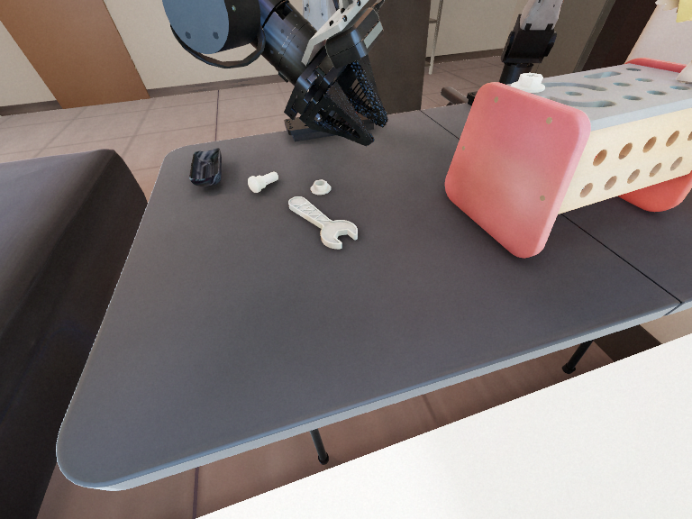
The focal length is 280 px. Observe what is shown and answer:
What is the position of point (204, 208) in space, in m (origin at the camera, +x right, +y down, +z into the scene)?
(-0.223, -0.080, 0.442)

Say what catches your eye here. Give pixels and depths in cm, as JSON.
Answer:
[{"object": "grey toy wrench", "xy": [304, 209], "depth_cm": 41.6}, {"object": "black case", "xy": [211, 170], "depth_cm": 51.9}, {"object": "white toy bolt", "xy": [259, 182], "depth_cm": 45.2}]

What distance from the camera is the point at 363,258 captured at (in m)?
0.35

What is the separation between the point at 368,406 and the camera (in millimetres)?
245

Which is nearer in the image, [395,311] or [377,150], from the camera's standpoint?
[395,311]

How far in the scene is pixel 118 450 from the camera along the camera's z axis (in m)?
0.22

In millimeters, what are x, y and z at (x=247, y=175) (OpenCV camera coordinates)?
(-179, -153, 509)

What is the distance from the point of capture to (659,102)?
26.9cm

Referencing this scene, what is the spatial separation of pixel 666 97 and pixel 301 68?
1.198 feet

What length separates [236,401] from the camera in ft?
0.79

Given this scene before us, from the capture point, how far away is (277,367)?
0.26m

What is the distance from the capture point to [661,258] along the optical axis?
0.34 metres

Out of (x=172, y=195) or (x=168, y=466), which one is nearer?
(x=168, y=466)

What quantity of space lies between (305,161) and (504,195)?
0.35 metres

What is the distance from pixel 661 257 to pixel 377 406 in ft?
1.27

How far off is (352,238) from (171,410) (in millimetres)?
263

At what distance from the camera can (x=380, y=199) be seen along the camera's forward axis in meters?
0.44

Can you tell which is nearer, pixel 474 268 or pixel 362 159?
pixel 474 268
